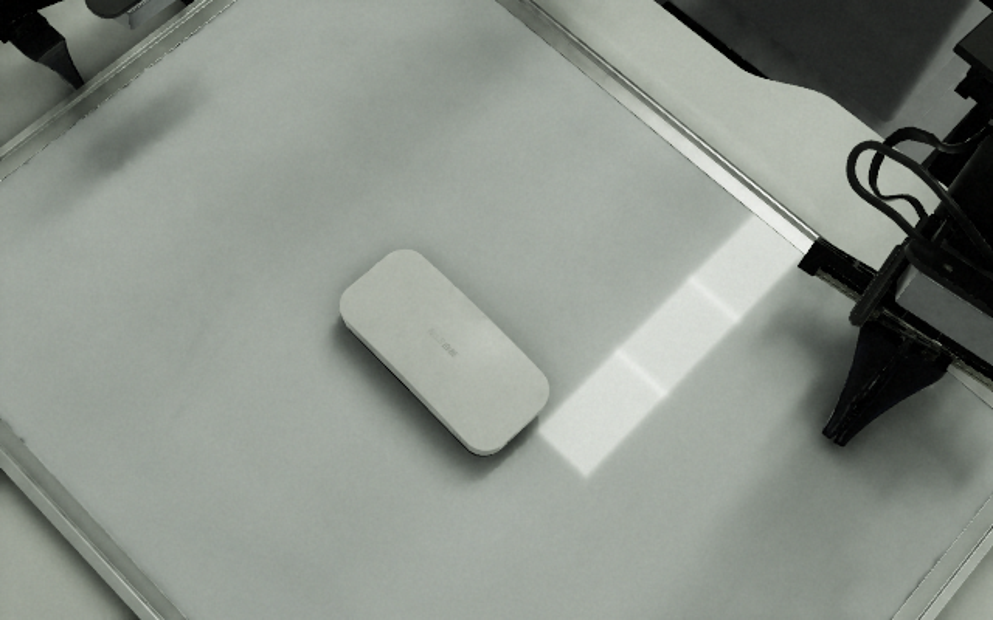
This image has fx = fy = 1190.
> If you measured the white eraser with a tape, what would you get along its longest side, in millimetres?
About 129 millimetres.
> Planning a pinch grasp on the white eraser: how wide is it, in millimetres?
About 61 millimetres.
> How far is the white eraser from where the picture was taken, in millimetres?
About 664 millimetres.
